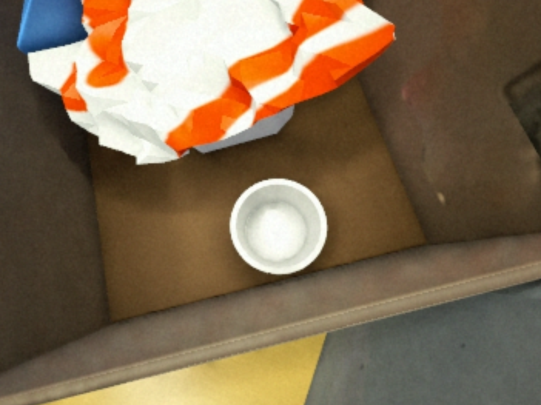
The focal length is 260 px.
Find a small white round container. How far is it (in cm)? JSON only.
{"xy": [273, 208], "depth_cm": 29.1}
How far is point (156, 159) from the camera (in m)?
0.224
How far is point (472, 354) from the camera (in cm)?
12.9
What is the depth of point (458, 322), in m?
0.144
